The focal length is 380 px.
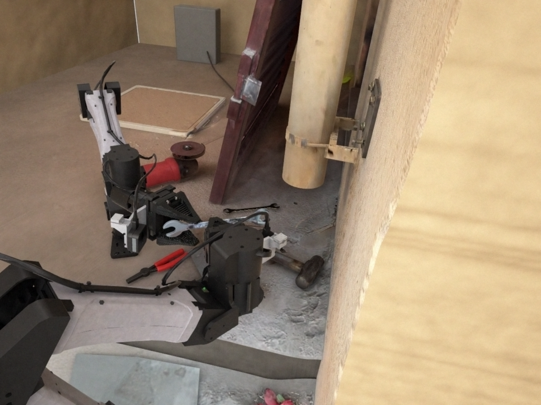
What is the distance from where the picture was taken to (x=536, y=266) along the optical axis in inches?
14.90

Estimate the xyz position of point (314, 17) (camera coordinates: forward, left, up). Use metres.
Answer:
(0.721, -0.083, 0.355)

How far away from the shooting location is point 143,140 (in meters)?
1.603

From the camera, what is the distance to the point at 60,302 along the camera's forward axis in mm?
340

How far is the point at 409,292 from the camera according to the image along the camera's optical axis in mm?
430

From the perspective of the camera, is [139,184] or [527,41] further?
[139,184]

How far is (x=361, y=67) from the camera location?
2180 mm

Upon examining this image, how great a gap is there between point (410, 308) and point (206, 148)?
4.118 feet

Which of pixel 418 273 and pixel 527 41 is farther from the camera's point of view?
pixel 418 273

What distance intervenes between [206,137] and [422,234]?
4.568ft

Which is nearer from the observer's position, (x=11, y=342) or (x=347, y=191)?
(x=11, y=342)

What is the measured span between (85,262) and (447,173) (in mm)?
921

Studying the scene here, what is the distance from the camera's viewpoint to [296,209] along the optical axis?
4.101 feet

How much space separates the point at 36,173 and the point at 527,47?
145.4cm

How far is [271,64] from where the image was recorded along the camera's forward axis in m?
1.515

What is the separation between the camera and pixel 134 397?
2.612 ft

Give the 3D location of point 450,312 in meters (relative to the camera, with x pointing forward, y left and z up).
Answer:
(0.435, -0.207, -0.127)
